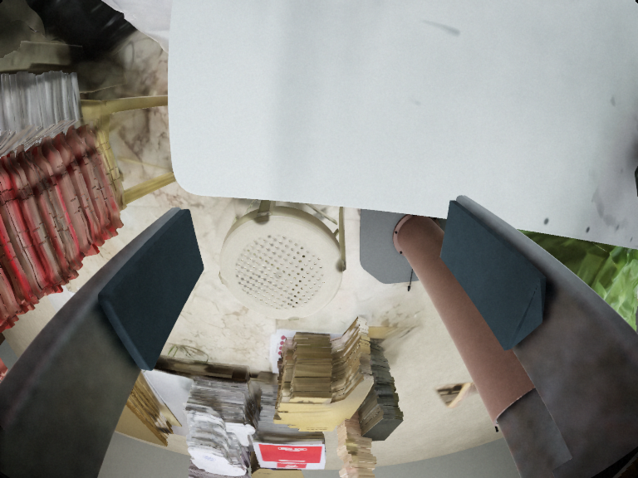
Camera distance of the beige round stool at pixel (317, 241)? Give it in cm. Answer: 61.6 centimetres
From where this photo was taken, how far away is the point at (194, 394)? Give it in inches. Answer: 48.1 inches
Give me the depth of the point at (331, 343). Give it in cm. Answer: 128.6 centimetres
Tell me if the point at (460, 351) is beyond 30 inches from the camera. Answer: no
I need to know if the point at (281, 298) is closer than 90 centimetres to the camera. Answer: yes
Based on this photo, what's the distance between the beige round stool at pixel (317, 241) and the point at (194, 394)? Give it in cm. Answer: 124.3 centimetres
